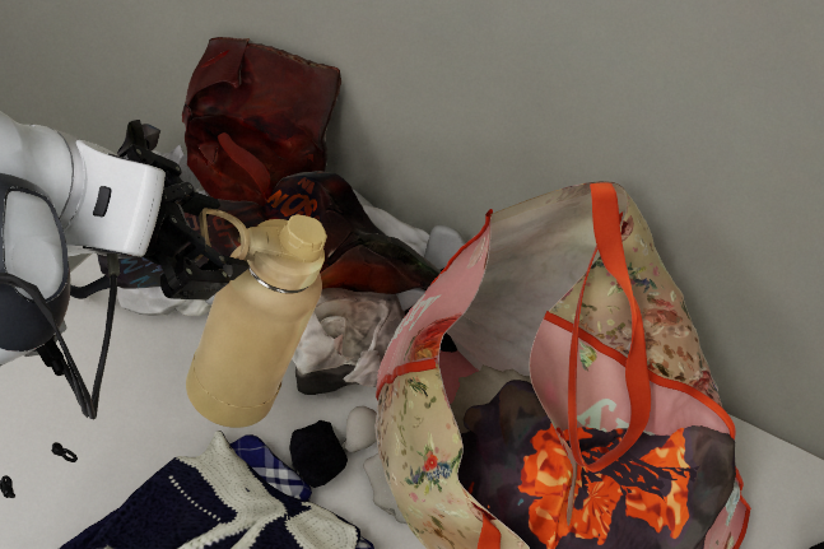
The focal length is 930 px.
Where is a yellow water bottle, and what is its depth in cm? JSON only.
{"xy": [232, 380], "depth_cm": 93.2}
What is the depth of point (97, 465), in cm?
119.9
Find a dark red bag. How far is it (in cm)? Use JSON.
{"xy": [269, 125], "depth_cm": 133.6}
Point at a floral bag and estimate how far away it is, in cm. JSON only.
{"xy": [576, 298], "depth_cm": 104.5}
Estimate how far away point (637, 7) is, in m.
1.006
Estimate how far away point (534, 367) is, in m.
1.026
